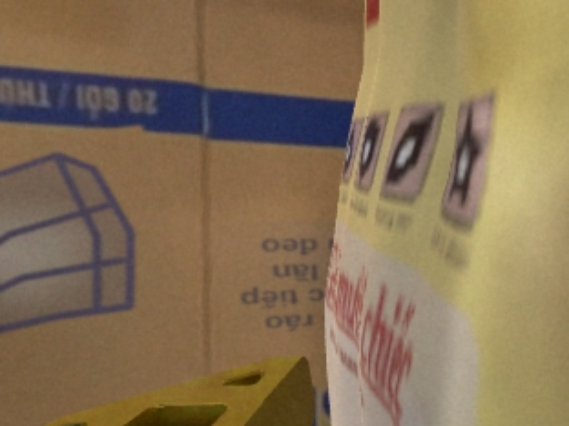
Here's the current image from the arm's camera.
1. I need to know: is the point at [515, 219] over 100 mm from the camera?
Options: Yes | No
No
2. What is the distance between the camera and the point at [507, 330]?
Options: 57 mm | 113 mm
57 mm
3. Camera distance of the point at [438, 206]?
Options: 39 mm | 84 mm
84 mm
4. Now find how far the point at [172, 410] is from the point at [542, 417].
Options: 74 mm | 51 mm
51 mm
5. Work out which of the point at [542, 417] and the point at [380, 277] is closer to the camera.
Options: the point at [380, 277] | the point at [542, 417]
the point at [542, 417]
